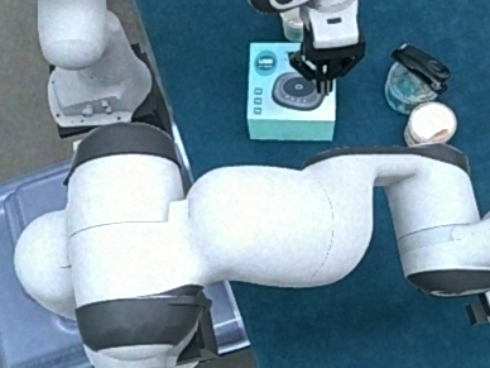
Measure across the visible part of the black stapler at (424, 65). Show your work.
Physical size ≈ 12.1 cm
Edges: (399, 45), (447, 84)
Size in the image = √((447 - 399)² + (84 - 45)²) = 62 px
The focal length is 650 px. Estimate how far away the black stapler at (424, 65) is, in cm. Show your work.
Depth = focal length × physical size / size in the image = 650 × 12.1 / 62 = 126.9 cm
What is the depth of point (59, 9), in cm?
100.2
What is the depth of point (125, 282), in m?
0.54
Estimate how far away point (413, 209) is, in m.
0.75
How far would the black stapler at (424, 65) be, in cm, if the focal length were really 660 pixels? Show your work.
Depth = focal length × physical size / size in the image = 660 × 12.1 / 62 = 128.8 cm
